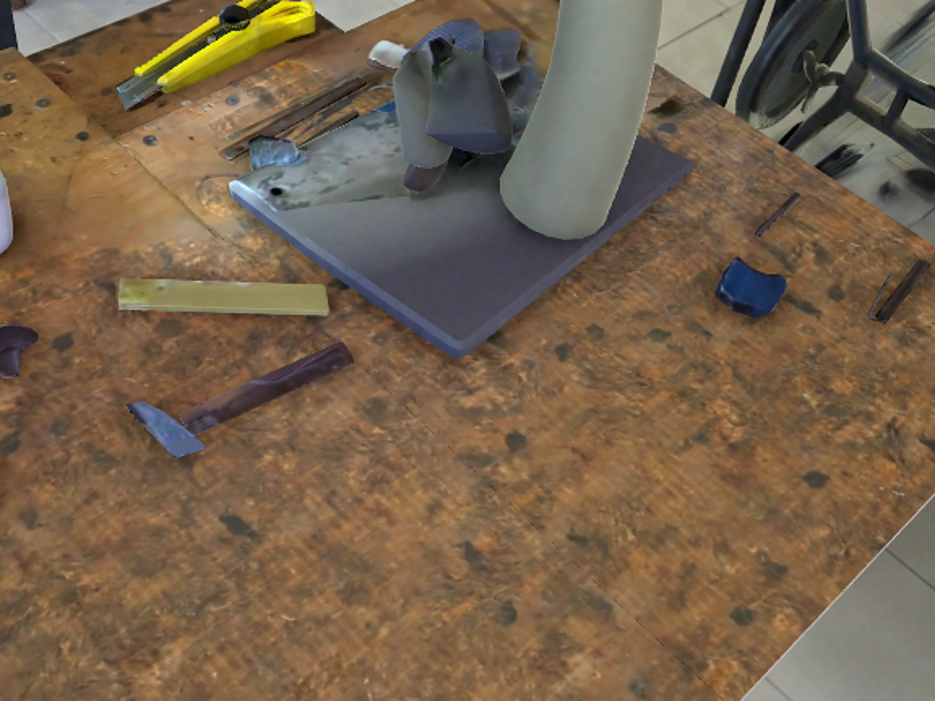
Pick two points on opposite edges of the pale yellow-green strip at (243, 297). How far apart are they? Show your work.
Physical size ~ 10.6 cm
Edges: (115, 293), (327, 300)
Size in the image = sqrt((327 - 115)**2 + (300 - 293)**2) = 212 px
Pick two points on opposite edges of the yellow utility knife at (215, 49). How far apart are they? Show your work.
Physical size ~ 3.3 cm
Edges: (204, 23), (224, 69)
Size in the image = sqrt((224 - 204)**2 + (69 - 23)**2) = 50 px
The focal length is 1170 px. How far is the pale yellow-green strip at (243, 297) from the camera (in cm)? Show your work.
Depth = focal length * physical size / size in the image = 1170 * 10.6 / 212 = 58.5 cm
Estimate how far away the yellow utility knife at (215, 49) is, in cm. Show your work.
Depth = focal length * physical size / size in the image = 1170 * 3.3 / 50 = 77.2 cm
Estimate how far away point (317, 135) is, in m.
0.680
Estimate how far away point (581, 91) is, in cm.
57.2
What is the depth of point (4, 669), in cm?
45.5
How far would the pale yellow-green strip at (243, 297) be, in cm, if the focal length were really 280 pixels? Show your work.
Depth = focal length * physical size / size in the image = 280 * 10.6 / 212 = 14.0 cm
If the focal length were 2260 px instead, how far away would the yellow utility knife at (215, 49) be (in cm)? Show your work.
Depth = focal length * physical size / size in the image = 2260 * 3.3 / 50 = 149.2 cm
